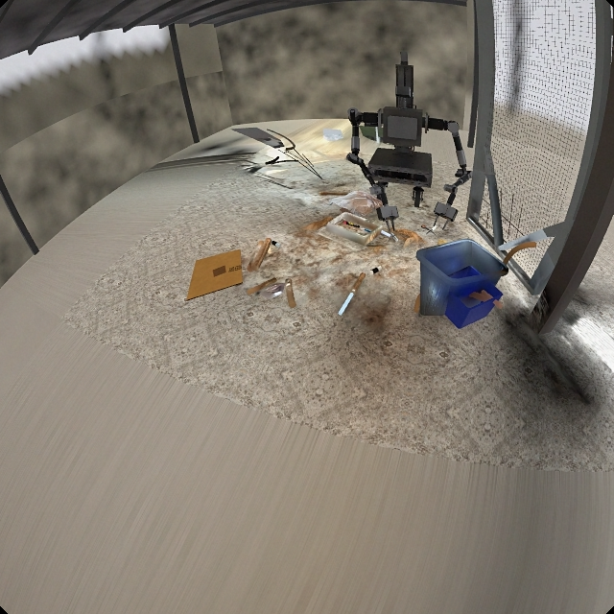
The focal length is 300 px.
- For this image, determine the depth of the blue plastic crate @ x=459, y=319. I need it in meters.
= 1.32
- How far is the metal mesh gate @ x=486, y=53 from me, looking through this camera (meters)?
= 1.02
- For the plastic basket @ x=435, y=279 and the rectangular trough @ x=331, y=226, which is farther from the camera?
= rectangular trough
